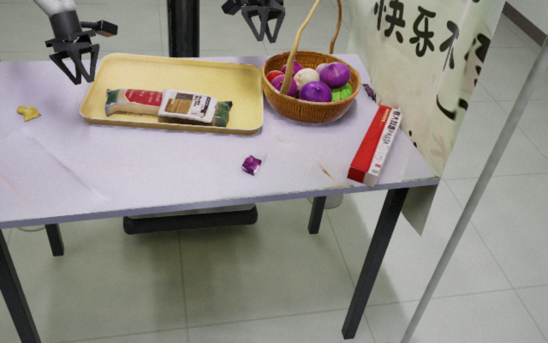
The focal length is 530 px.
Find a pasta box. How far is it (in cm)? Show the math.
Location: (375, 146)
Edges: (362, 139), (388, 150)
Size in the image = sqrt((388 - 362)^2 + (150 - 139)^2) = 28 px
Actual size: about 6.6 cm
Depth = focal length * actual size / size in the image = 530 * 6.6 / 28 = 124.9 cm
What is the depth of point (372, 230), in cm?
211.4
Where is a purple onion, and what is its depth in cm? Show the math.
Location: (329, 73)
Edges: (325, 65), (345, 84)
Size in the image = sqrt((345 - 325)^2 + (84 - 65)^2) = 28 px
Actual size: about 7.2 cm
Depth = focal length * actual size / size in the image = 530 * 7.2 / 28 = 136.3 cm
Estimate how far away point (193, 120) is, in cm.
128.9
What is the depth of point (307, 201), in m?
2.20
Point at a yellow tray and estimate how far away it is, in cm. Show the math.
Location: (213, 81)
Edges: (88, 87), (262, 100)
Size in the image = sqrt((262 - 88)^2 + (100 - 87)^2) = 174 px
Actual size: about 44.9 cm
Depth = focal length * actual size / size in the image = 530 * 44.9 / 174 = 136.8 cm
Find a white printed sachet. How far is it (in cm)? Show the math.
Location: (172, 100)
Edges: (161, 102), (214, 109)
Size in the image = sqrt((214 - 161)^2 + (109 - 102)^2) = 53 px
Actual size: about 13.1 cm
Depth = focal length * actual size / size in the image = 530 * 13.1 / 53 = 131.0 cm
